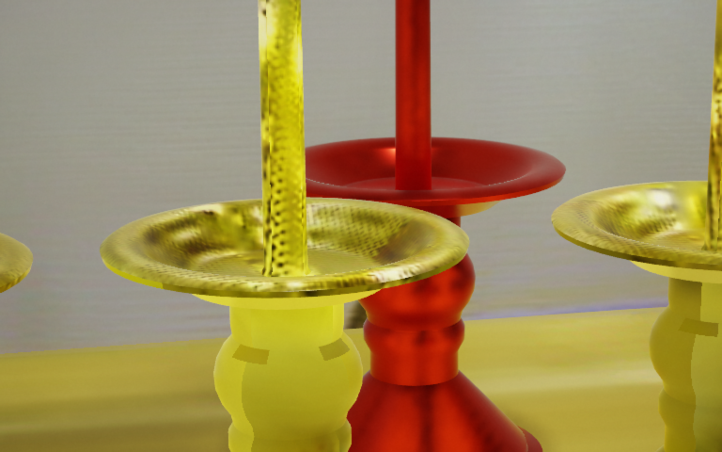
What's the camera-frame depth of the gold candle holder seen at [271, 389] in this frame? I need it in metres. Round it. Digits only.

0.32

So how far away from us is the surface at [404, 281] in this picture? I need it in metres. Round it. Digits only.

0.30

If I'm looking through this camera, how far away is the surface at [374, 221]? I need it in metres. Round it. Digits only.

0.35

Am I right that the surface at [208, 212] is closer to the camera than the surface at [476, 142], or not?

Yes

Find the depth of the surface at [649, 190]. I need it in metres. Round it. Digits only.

0.37

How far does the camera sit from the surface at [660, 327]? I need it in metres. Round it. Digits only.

0.35

